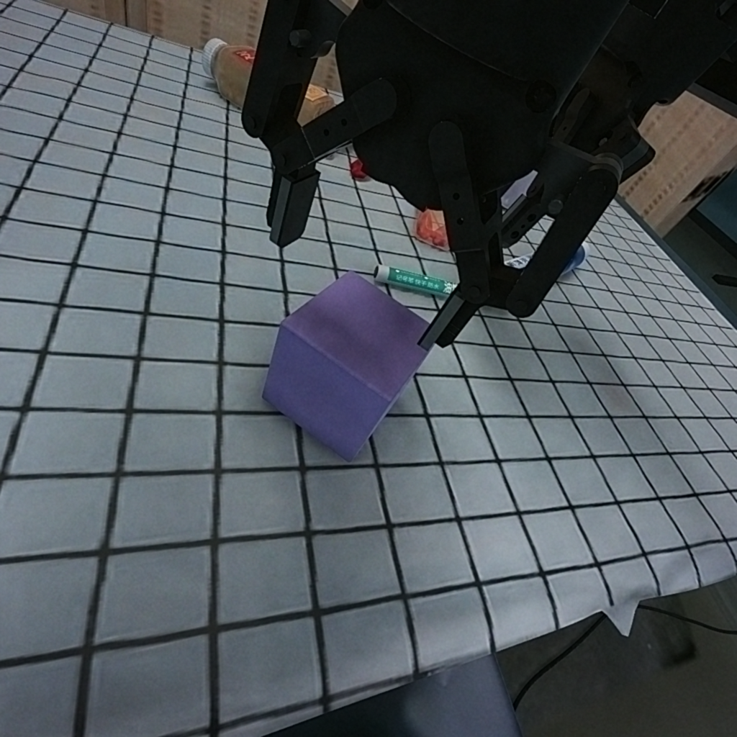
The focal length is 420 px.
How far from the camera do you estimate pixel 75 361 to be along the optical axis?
23.9 centimetres

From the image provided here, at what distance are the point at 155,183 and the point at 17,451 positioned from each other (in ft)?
0.848

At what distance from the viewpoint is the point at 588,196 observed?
0.134 m

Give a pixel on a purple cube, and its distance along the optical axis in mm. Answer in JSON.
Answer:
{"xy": [345, 337], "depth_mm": 222}

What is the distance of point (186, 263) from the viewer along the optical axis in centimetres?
31.6

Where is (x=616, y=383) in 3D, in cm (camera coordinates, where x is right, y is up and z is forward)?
(24.3, -1.5, 41.0)

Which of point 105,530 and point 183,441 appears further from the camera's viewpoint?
point 183,441

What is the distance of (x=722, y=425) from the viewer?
0.427 metres

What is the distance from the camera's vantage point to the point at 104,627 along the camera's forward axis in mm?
173

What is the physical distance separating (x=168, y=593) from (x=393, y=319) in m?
0.176

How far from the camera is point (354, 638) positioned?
0.201 m

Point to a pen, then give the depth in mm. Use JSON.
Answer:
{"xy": [386, 273], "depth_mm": 374}

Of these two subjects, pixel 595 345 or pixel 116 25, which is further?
pixel 116 25

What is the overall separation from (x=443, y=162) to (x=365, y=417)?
128mm

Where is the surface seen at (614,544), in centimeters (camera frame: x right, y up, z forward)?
(16.9, -12.1, 28.7)

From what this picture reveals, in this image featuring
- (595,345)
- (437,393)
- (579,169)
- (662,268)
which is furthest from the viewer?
(662,268)

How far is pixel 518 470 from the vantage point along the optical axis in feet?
0.983

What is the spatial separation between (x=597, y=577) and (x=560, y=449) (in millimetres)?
93

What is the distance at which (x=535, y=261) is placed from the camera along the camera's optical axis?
154mm
